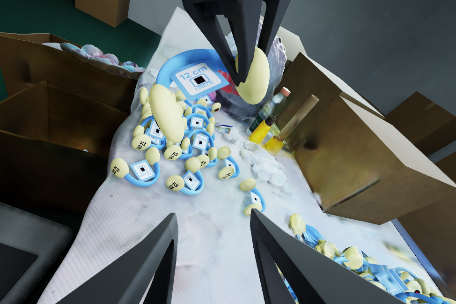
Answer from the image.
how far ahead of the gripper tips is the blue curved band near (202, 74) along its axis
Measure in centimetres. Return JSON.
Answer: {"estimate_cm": 12.5}
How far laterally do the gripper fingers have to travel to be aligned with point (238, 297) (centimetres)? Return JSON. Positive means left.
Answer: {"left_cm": -4.8}
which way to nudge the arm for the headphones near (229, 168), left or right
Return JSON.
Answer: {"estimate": "right"}
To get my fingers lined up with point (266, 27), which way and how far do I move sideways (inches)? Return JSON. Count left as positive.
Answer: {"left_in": -1.8}
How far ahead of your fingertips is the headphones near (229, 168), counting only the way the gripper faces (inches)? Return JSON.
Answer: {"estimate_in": 15.5}
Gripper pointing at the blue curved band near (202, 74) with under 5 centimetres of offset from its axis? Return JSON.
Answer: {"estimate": false}
